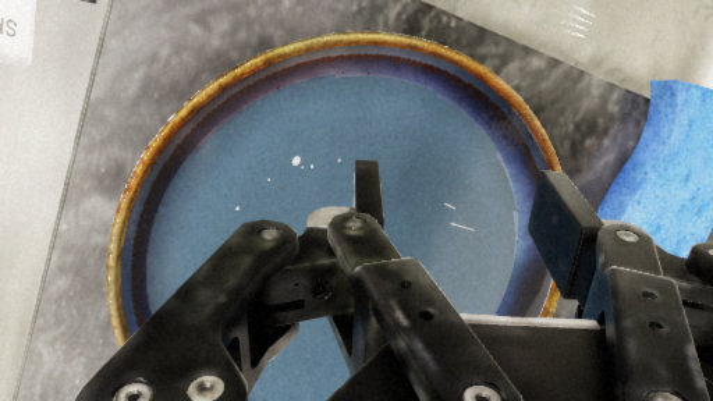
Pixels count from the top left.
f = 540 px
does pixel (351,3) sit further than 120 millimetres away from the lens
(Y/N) Y
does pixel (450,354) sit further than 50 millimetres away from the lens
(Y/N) Y
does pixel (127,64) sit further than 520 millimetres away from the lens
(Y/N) N
